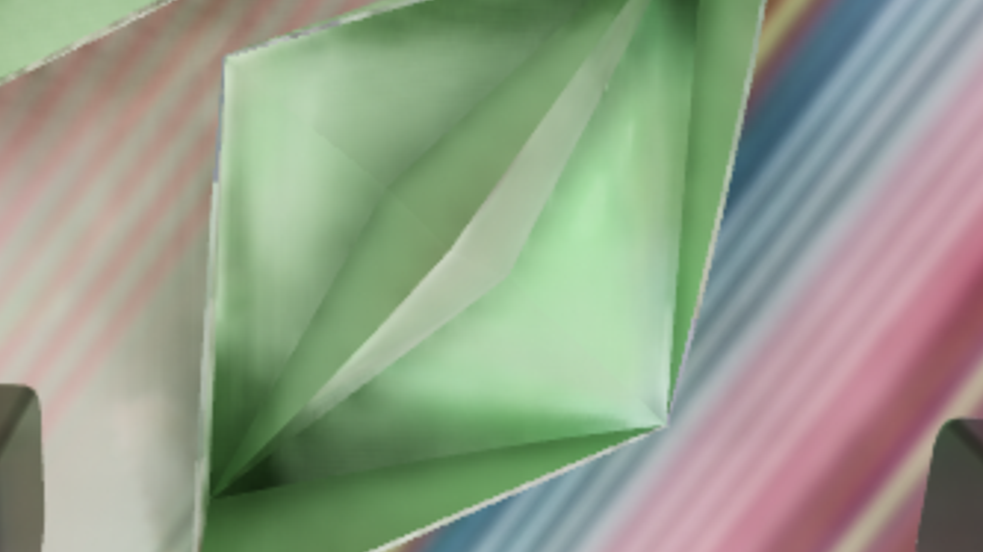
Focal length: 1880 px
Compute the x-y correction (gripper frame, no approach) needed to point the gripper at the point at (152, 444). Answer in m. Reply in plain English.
Go 0.024 m left and 0.020 m down.
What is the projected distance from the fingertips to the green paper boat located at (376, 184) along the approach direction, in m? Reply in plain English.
Roughly 0.043 m.
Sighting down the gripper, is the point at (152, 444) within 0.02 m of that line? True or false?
False.
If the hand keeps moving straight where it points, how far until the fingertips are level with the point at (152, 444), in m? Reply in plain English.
Around 0.039 m to go.
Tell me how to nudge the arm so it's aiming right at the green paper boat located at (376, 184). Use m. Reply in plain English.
0.006 m left and 0.003 m up.
